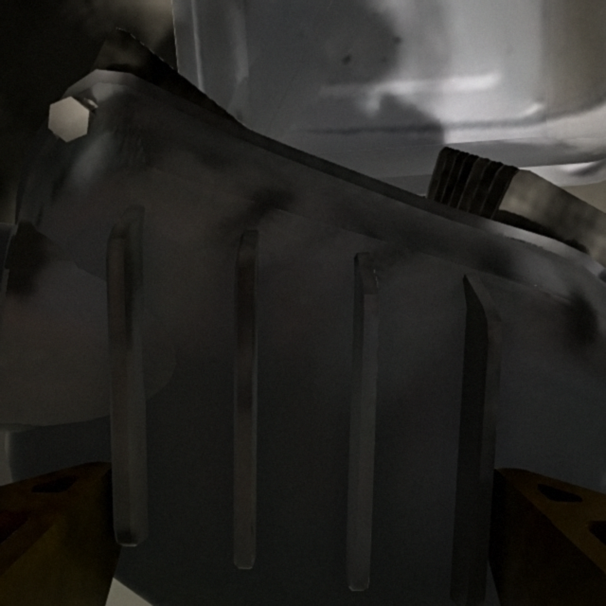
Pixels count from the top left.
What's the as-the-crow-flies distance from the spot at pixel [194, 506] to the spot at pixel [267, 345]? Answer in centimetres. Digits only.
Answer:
3.4
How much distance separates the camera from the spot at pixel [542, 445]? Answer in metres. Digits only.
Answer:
0.099
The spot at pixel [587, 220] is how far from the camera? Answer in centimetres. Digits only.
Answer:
13.9
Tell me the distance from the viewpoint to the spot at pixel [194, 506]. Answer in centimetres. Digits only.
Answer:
10.0
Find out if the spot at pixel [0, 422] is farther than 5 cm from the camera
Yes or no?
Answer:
yes
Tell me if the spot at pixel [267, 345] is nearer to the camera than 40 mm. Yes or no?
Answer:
no
